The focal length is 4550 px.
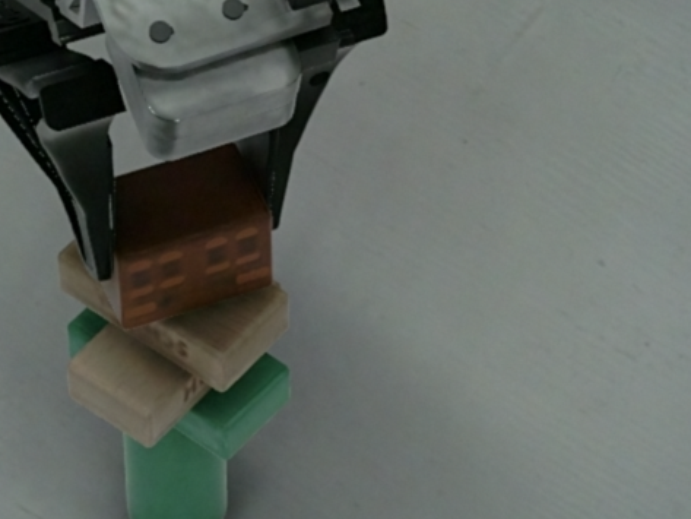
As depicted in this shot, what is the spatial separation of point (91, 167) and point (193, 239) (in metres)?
0.051

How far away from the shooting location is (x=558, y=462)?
1387 millimetres

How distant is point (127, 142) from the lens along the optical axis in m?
1.469

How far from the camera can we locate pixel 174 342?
1280mm

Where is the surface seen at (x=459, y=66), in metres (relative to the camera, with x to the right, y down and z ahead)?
(0.037, -0.063, 1.492)

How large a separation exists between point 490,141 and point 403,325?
0.082 m

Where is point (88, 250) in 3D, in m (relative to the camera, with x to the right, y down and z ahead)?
(-0.072, -0.002, 1.268)

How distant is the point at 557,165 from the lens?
146.4cm

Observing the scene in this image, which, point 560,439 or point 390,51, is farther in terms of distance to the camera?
point 390,51

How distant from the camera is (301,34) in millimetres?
1124

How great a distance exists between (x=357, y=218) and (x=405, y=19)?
88mm

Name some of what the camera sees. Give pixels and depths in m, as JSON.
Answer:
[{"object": "tan wood block", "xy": [135, 407], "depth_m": 1.280}]

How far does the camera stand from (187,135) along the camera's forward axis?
3.658 feet

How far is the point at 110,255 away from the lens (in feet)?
4.119

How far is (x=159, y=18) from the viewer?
111.1cm

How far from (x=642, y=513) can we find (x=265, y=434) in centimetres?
11.8

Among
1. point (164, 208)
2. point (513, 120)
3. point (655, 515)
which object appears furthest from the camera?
point (513, 120)

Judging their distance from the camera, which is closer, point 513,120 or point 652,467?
point 652,467
